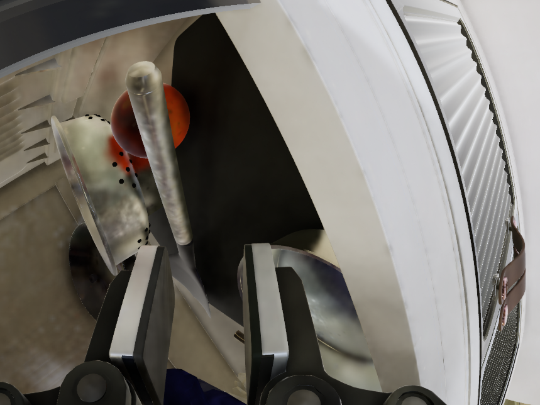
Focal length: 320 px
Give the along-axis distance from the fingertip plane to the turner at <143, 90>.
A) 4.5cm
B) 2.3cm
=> B)
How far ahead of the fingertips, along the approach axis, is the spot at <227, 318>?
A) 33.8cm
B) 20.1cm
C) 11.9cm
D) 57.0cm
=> C)
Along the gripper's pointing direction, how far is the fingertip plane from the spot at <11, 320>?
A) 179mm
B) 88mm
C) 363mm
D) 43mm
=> B)
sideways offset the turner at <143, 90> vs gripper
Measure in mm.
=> left 19mm
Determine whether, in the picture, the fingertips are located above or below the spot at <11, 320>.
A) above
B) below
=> A)
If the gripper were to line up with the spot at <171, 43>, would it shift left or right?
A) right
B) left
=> B)
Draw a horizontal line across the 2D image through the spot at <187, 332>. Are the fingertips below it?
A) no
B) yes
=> A)
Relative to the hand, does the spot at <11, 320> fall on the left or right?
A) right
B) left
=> B)
